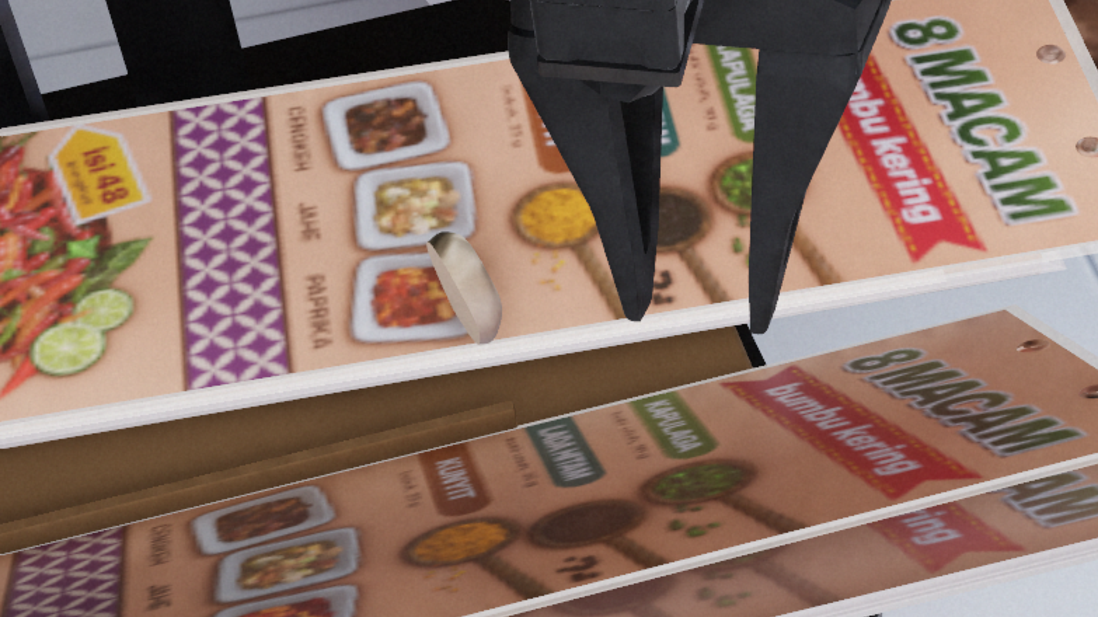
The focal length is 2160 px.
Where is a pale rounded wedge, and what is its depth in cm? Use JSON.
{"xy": [483, 306], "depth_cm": 59.2}
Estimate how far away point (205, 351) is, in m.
0.615
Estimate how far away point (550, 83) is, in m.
0.442
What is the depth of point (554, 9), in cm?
36.0
